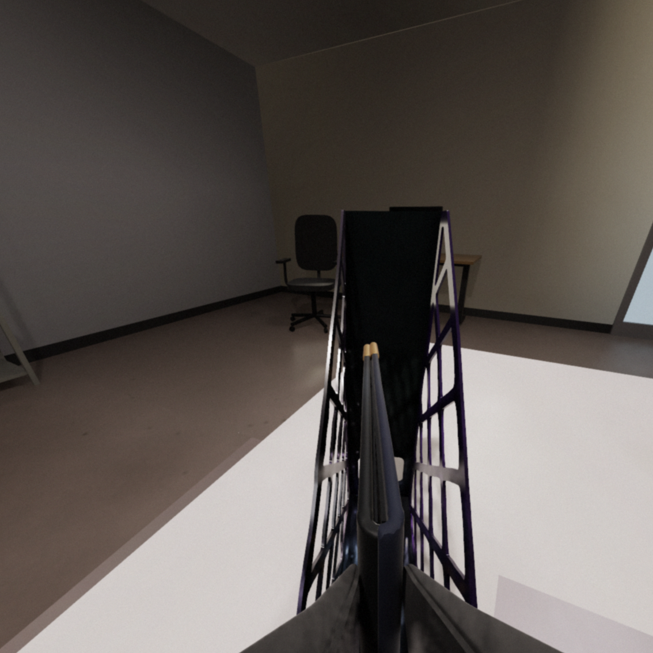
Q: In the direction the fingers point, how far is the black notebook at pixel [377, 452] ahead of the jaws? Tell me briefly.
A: The black notebook: 0.023 m.
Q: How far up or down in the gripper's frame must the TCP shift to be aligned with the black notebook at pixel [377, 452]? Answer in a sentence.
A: Shift 0.026 m up.
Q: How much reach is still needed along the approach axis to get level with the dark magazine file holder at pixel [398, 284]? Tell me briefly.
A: Approx. 0.185 m.
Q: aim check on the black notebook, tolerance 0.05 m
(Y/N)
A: Y
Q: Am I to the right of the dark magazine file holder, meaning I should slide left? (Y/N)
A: N
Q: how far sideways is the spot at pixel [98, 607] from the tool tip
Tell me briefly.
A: About 0.229 m to the left.
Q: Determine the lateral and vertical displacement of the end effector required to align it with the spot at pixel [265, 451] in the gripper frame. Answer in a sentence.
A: You'd move 0.148 m to the left and 0.155 m down.
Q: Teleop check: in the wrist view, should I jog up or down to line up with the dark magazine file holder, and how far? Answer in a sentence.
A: Nudge it 0.075 m up.
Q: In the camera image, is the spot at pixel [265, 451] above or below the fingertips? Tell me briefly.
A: In the camera image, the spot at pixel [265, 451] is above the fingertips.
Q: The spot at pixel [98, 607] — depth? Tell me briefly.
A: 0.246 m.
